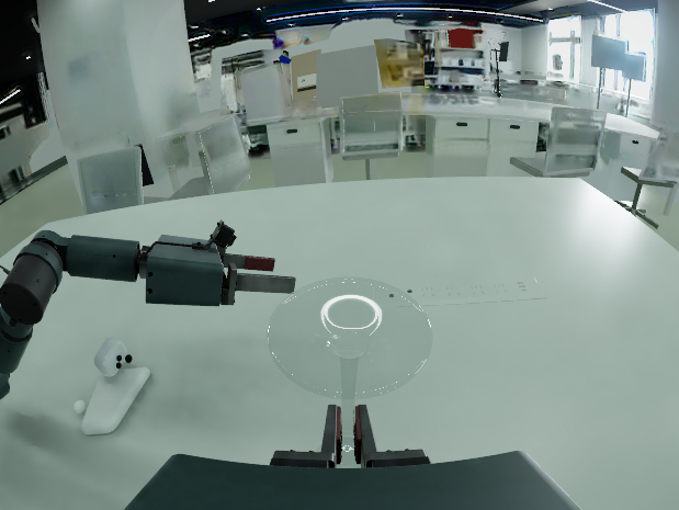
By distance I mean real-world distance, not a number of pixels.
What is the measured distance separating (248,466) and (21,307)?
292mm

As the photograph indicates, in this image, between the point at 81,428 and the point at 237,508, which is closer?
the point at 237,508

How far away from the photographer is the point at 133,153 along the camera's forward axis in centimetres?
128.2

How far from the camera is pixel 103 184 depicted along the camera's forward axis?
4.877 feet

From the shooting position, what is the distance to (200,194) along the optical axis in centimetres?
189.7

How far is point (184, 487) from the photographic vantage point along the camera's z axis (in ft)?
0.290

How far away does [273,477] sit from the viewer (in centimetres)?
10.1

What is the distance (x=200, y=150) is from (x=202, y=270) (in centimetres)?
139.5

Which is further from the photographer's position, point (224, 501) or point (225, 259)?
point (225, 259)

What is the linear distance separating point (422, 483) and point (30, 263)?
1.190 ft

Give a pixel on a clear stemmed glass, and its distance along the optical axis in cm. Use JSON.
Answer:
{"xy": [341, 321], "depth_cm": 13.9}

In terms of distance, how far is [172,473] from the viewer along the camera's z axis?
0.312ft

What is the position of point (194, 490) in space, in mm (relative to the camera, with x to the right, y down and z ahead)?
(-49, 79, 88)

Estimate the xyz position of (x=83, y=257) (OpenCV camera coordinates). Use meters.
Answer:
(-0.270, 0.001, 0.287)

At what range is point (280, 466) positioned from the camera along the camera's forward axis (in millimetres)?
109

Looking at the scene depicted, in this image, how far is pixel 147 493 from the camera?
0.265 ft

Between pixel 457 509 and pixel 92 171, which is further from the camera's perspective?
pixel 92 171

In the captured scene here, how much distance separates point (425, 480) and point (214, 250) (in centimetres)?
33.0
